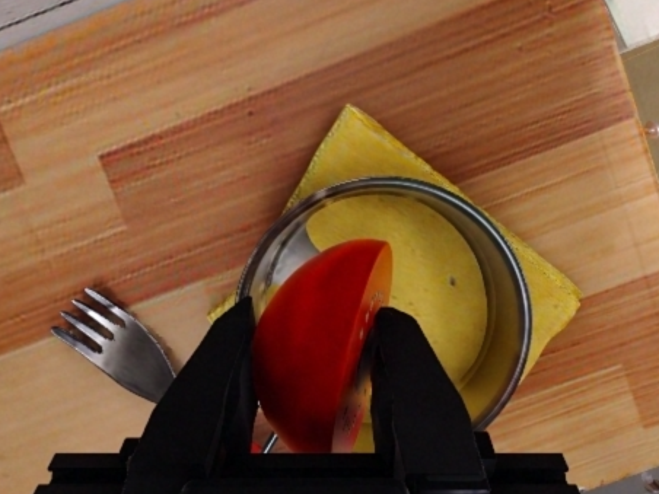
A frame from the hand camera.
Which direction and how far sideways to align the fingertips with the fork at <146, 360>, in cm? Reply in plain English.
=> Lining my fingers up with the fork at <146, 360> takes a sideways move of 7.1 centimetres left.
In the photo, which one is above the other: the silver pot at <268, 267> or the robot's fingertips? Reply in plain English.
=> In the photo, the silver pot at <268, 267> is above the robot's fingertips.
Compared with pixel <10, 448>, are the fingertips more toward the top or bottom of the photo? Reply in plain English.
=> The fingertips are closer to the top edge than pixel <10, 448>.
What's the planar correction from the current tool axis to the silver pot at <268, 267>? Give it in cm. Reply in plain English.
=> The sideways and vertical offset from the gripper's axis to the silver pot at <268, 267> is 2.0 centimetres left and 1.4 centimetres down.
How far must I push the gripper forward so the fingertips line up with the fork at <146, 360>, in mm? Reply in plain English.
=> In the gripper's forward direction, the gap from the tips to the fork at <146, 360> measures 45 millimetres.
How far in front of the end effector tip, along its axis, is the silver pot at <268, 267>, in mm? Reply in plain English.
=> Depth-wise, along the approach, the silver pot at <268, 267> lies in front of the fingers by 57 millimetres.
